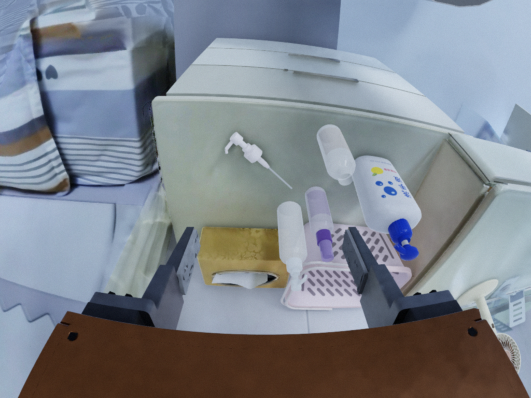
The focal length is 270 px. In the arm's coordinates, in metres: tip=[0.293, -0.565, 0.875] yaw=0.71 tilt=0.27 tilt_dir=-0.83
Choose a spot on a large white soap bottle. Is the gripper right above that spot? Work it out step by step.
Large white soap bottle: at (379, 181)
Spot straight below the gripper: (264, 30)
Error right in the image ~ 0.164 m
Error up in the image ~ -0.111 m
Image right, in the arm's axes = (cos(yaw), sin(yaw)) = (cos(0.71), sin(0.71)) = (0.758, 0.652)
Image up, in the arm's axes = (-sin(yaw), cos(yaw)) = (-0.652, 0.758)
Move = error right * image right + error up * image up = 0.164 * (0.758, 0.652) + (-0.111) * (-0.652, 0.758) = (0.197, 0.023) m
Goal = tip + move = (0.293, -0.565) + (0.197, 0.023) = (0.490, -0.542) m
Length of the move = sqrt(0.197**2 + 0.023**2) = 0.198 m
Lined up (within 0.02 m)? 0.198 >= 0.02, so no
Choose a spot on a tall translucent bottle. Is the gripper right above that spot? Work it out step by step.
Tall translucent bottle: at (295, 240)
Spot straight below the gripper: (264, 30)
Error right in the image ~ 0.045 m
Error up in the image ~ -0.216 m
Image right, in the arm's axes = (cos(yaw), sin(yaw)) = (cos(0.71), sin(0.71)) = (0.758, 0.652)
Image up, in the arm's axes = (-sin(yaw), cos(yaw)) = (-0.652, 0.758)
Move = error right * image right + error up * image up = 0.045 * (0.758, 0.652) + (-0.216) * (-0.652, 0.758) = (0.175, -0.134) m
Goal = tip + move = (0.293, -0.565) + (0.175, -0.134) = (0.468, -0.699) m
Length of the move = sqrt(0.175**2 + (-0.134)**2) = 0.220 m
Lined up (within 0.02 m)? 0.220 >= 0.02, so no
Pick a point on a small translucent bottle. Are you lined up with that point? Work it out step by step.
Small translucent bottle: at (339, 166)
Spot straight below the gripper: (264, 30)
Error right in the image ~ 0.090 m
Error up in the image ~ -0.069 m
Image right, in the arm's axes = (cos(yaw), sin(yaw)) = (cos(0.71), sin(0.71)) = (0.758, 0.652)
Image up, in the arm's axes = (-sin(yaw), cos(yaw)) = (-0.652, 0.758)
Move = error right * image right + error up * image up = 0.090 * (0.758, 0.652) + (-0.069) * (-0.652, 0.758) = (0.113, 0.006) m
Goal = tip + move = (0.293, -0.565) + (0.113, 0.006) = (0.406, -0.559) m
Length of the move = sqrt(0.113**2 + 0.006**2) = 0.113 m
Lined up (within 0.02 m)? 0.113 >= 0.02, so no
